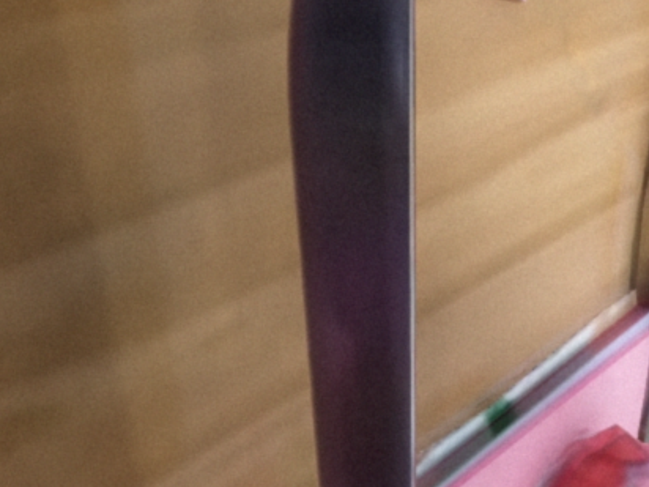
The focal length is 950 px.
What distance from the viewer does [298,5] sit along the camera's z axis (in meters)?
0.08

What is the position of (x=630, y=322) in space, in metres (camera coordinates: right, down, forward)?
(0.112, 0.028, 0.340)

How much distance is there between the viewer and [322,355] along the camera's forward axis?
91 mm

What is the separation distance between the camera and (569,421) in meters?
0.32

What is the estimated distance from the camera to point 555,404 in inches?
12.12

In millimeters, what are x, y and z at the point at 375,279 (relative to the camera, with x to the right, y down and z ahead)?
(5, 3, 86)

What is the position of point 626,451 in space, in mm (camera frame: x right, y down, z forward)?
(101, 69, 307)

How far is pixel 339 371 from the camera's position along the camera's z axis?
91 mm

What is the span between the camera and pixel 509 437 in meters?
0.29

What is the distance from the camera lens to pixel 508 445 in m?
0.29

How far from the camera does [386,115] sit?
0.264 feet

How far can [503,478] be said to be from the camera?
29.0cm
